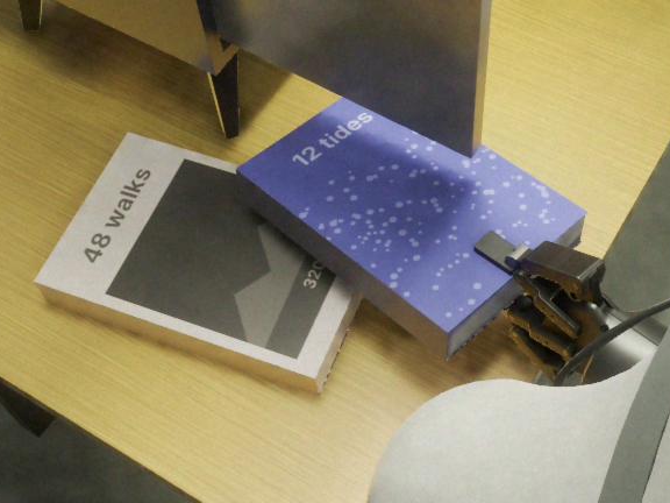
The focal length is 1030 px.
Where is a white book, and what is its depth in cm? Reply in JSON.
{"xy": [293, 318], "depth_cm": 85.6}
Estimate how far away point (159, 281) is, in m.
0.882
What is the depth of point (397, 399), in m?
0.852
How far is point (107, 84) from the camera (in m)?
1.049
